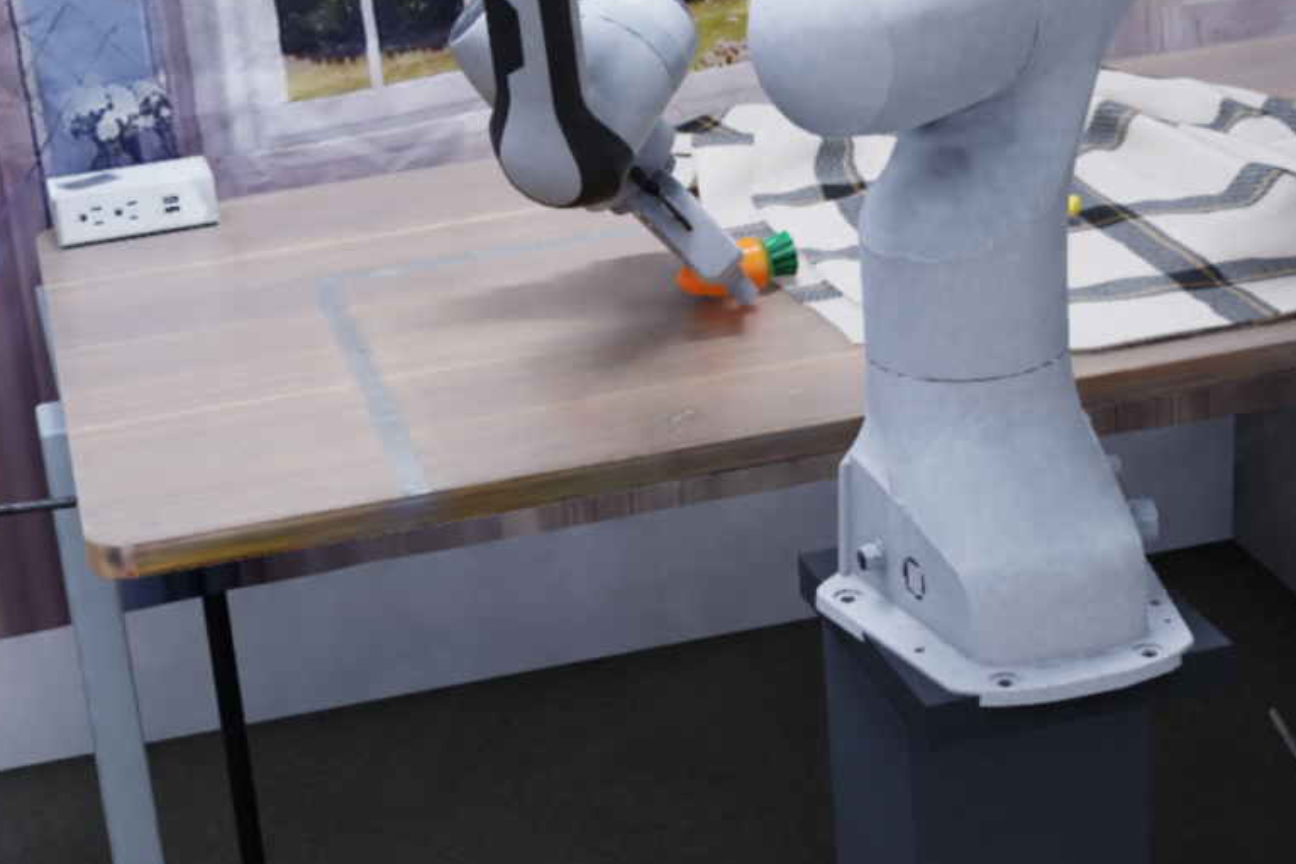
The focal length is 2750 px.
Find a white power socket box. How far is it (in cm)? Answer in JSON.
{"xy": [148, 209], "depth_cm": 236.3}
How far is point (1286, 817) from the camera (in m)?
2.956
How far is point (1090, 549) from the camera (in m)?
1.421
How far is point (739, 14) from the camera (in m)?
2.521
